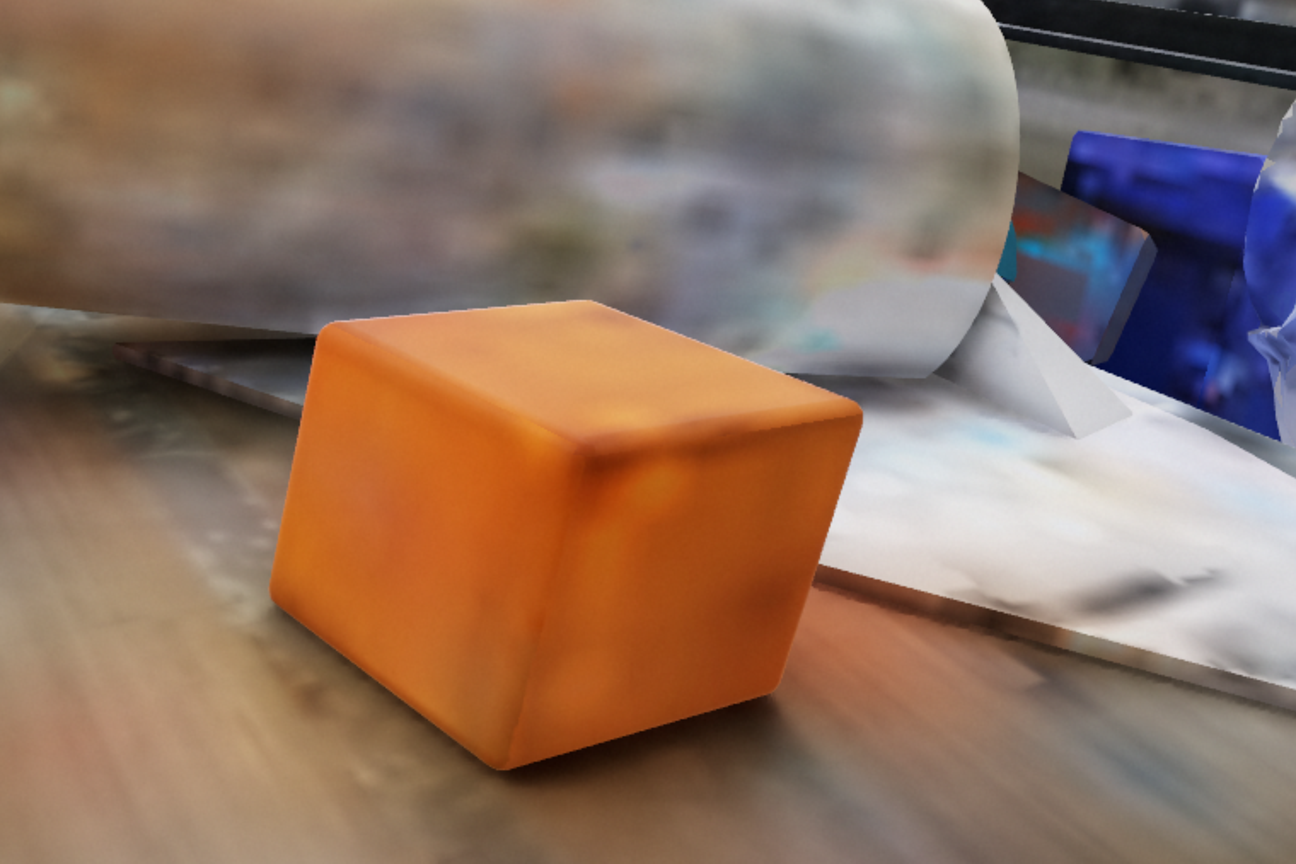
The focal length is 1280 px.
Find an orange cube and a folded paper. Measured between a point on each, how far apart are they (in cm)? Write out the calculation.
Orange cube: pixel (573, 529), depth ~ 17.3 cm
Folded paper: pixel (1020, 368), depth ~ 32.6 cm
Offset in the image plane ~ 12.1 cm
Depth offset = 32.6 - 17.3 = 15.3 cm
Straight-line distance = sqrt(offset in the image plane**2 + depth offset**2) = sqrt(12.1**2 + 15.3**2) = 19.5 cm
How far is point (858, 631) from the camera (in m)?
0.23
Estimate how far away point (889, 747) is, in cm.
20.0
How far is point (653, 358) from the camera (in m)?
0.20
